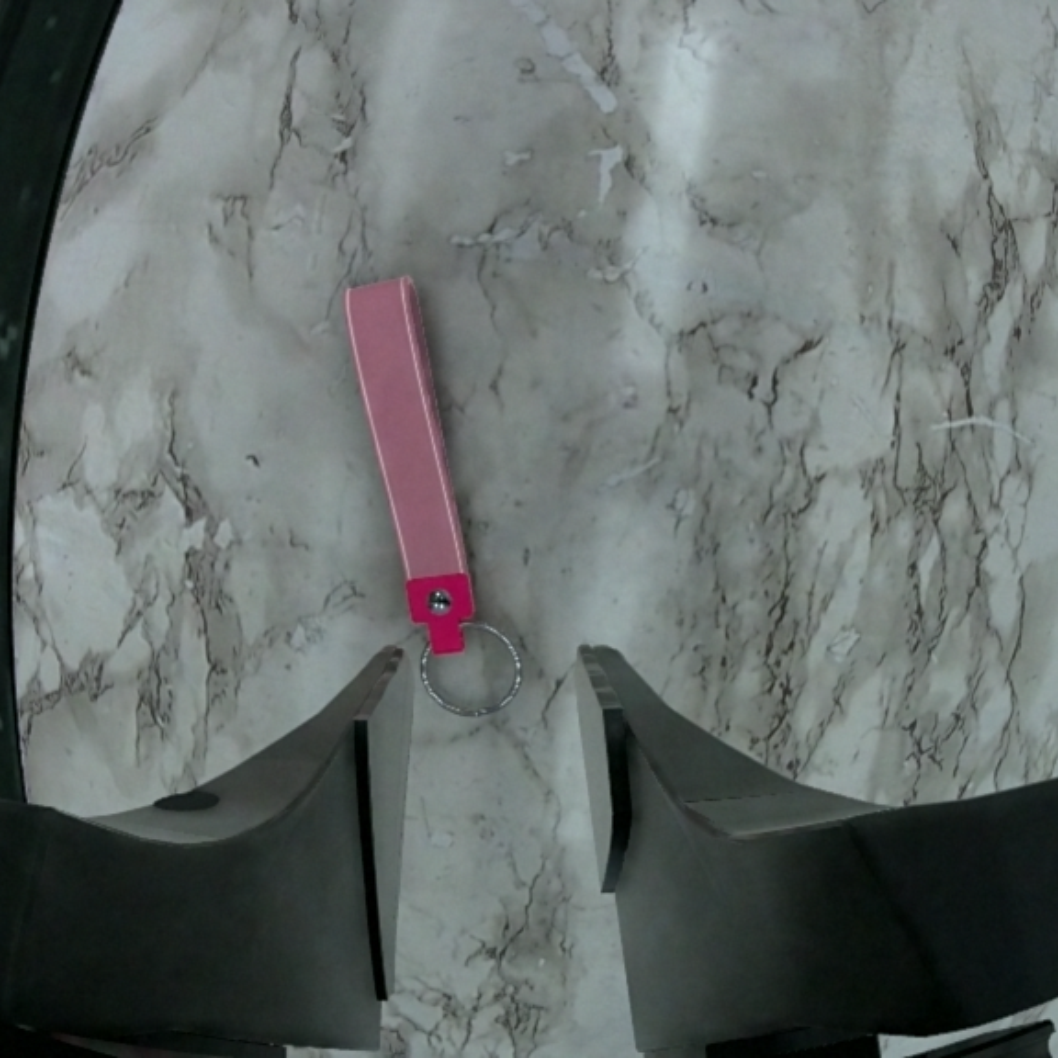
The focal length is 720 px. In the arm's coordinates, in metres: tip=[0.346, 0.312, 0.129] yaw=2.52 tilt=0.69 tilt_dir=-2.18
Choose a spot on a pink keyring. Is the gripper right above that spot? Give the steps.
Pink keyring: pixel (432, 594)
Going straight down, the gripper lands at: (509, 566)
Offset right in the image ≈ -0.021 m
Offset up in the image ≈ -0.005 m
Image right, in the arm's axes = (cos(yaw), sin(yaw)) = (cos(2.52), sin(2.52)) = (-0.813, 0.582)
Image up, in the arm's axes = (-sin(yaw), cos(yaw)) = (-0.582, -0.813)
Move = offset right × image right + offset up × image up = -0.021 × (-0.813, 0.582) + (-0.005) × (-0.582, -0.813) = (0.020, -0.008) m
Goal = tip + move = (0.346, 0.312) + (0.020, -0.008) = (0.366, 0.304) m
Distance to move = √(0.020² + (-0.008)²) = 0.022 m
Lined up (within 0.02 m)? 0.022 ≥ 0.02, so no
